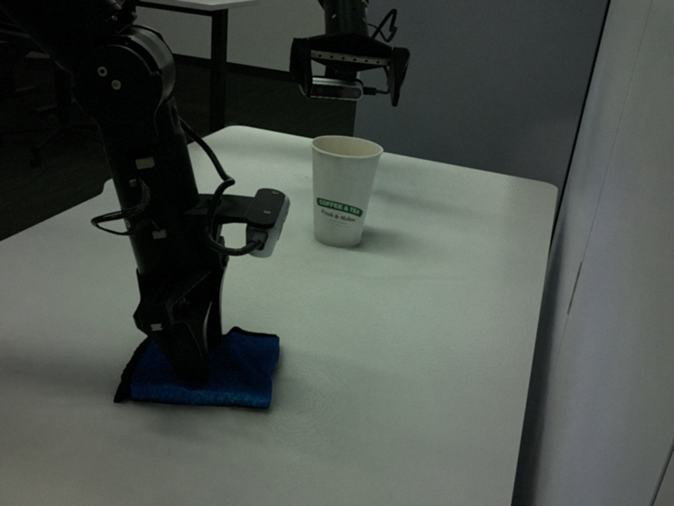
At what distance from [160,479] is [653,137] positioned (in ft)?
1.191

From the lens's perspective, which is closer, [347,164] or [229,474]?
[229,474]

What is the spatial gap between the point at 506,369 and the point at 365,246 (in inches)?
10.79

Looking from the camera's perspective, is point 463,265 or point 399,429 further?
point 463,265

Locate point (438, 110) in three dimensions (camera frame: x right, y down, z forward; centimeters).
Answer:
(20.7, -29.0, 143.1)

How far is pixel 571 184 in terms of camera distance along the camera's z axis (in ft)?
3.884

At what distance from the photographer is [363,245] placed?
855 millimetres

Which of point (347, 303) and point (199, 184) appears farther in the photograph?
point (199, 184)

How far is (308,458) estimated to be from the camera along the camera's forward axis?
1.637 feet

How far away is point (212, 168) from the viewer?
1067mm

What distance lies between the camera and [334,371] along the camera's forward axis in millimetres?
603

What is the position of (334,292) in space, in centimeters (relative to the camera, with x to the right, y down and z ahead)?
(-0.3, 4.1, 73.6)

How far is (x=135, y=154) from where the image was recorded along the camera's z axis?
48.8 cm

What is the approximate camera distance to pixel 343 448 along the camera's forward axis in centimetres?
51.2

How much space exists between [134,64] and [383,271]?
415 millimetres

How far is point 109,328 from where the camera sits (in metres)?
0.630

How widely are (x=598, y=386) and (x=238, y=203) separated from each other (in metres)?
0.288
